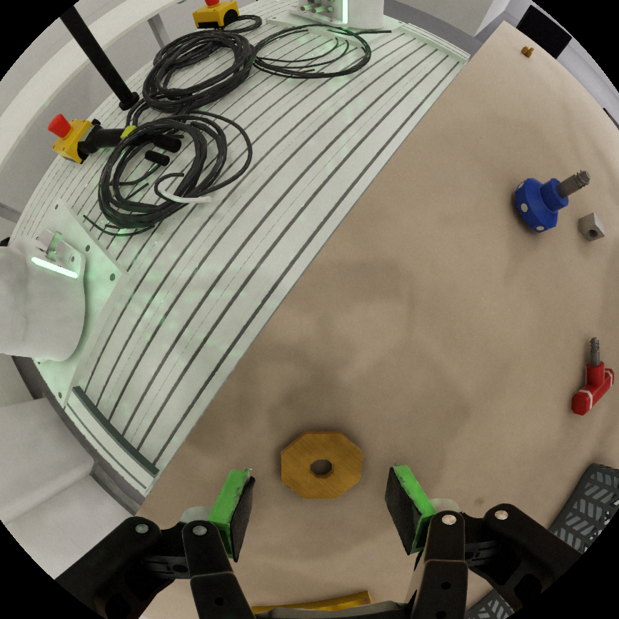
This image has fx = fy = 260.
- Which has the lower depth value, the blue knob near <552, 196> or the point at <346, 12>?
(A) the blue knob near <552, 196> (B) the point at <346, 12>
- (A) the blue knob near <552, 196>
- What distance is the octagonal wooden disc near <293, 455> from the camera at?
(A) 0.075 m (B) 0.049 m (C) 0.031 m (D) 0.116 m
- (D) 0.116 m
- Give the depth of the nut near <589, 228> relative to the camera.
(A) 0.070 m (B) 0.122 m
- (B) 0.122 m
